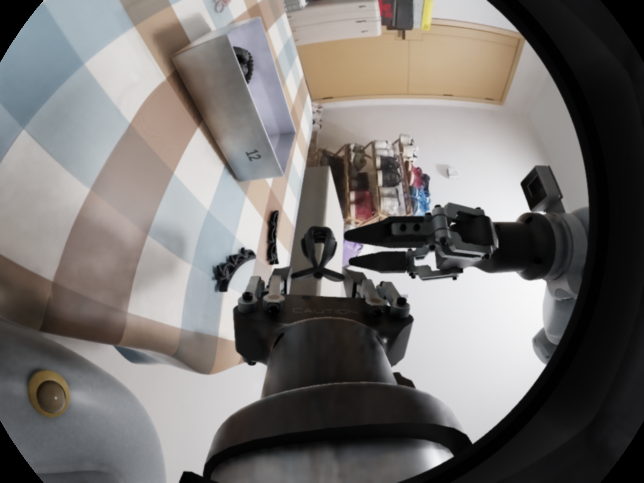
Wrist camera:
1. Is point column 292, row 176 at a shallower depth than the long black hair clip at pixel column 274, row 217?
no
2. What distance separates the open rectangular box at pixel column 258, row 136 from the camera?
0.253 meters
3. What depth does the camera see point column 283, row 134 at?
0.357 meters
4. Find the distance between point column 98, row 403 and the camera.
0.200 meters
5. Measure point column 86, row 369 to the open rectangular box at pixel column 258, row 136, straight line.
0.406 meters
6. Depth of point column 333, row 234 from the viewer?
0.214 meters
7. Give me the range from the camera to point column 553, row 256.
0.163 meters
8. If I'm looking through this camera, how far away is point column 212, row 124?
0.239 meters
